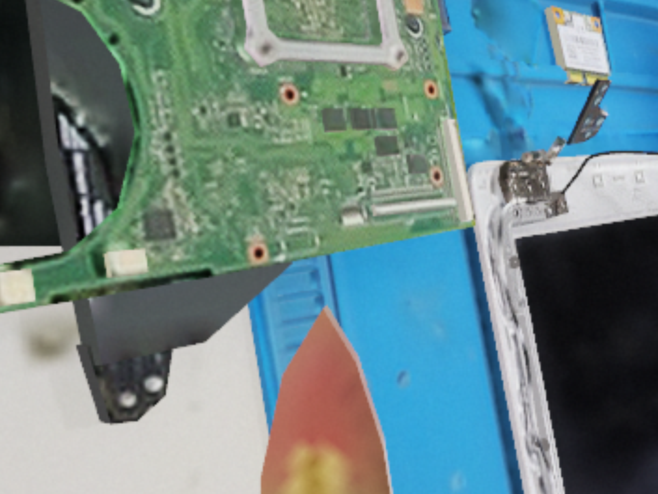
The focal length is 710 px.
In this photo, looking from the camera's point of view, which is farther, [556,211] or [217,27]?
[556,211]

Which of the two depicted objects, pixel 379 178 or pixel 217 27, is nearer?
pixel 217 27

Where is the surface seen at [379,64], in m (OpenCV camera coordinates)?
(0.013, -0.047, 0.184)

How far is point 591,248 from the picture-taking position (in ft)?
0.852

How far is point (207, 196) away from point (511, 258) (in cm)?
11.5

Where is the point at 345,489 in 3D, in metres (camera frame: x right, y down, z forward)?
(0.002, 0.033, 0.095)

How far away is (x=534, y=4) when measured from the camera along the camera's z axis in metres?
0.268

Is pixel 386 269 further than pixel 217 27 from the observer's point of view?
Yes

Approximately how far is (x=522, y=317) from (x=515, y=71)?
8.8 cm

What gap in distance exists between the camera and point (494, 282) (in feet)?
0.753

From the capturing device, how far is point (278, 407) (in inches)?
3.82

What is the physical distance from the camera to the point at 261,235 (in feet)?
0.523

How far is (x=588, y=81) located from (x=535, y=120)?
36 mm

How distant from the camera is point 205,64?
157 mm

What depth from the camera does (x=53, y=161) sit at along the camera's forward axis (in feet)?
0.496

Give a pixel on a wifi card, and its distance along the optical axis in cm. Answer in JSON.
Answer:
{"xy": [588, 49], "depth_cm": 27.6}

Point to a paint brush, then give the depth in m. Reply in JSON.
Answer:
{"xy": [319, 493], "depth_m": 0.095}

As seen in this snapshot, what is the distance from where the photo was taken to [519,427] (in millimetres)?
220

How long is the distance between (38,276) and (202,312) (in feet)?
0.122
